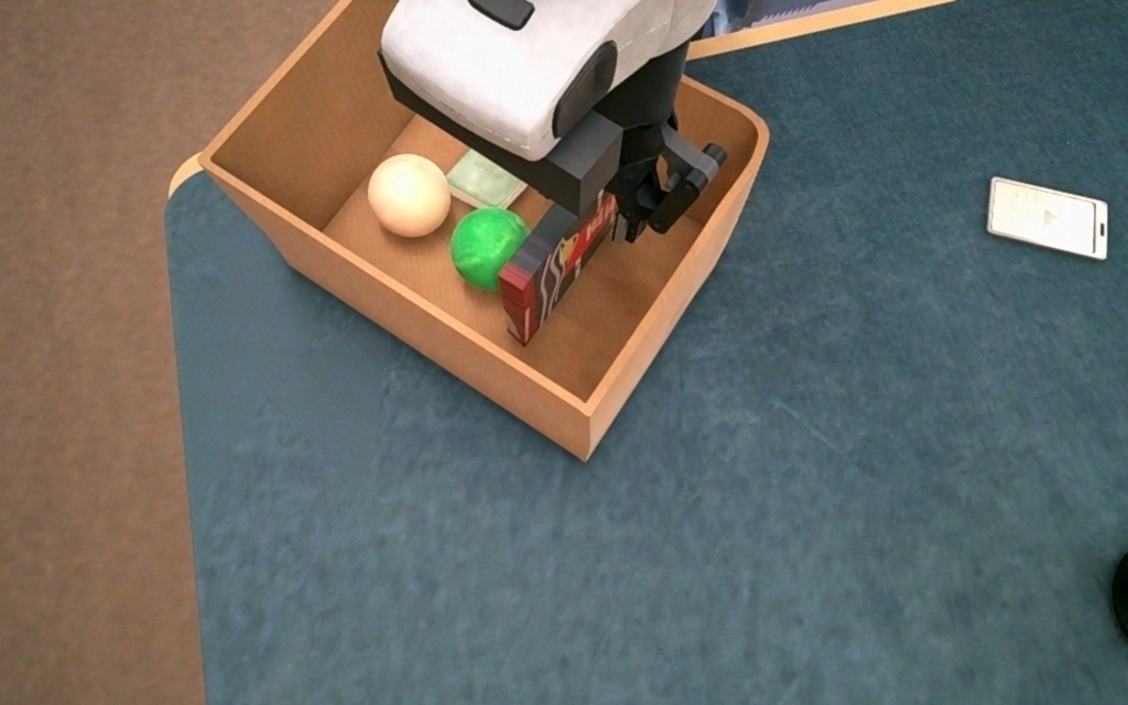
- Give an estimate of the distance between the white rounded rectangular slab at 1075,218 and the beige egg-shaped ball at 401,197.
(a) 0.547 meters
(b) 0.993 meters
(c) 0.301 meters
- a
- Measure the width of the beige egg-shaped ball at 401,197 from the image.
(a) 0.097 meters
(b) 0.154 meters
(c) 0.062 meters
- c
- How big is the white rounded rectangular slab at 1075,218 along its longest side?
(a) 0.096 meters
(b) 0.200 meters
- a
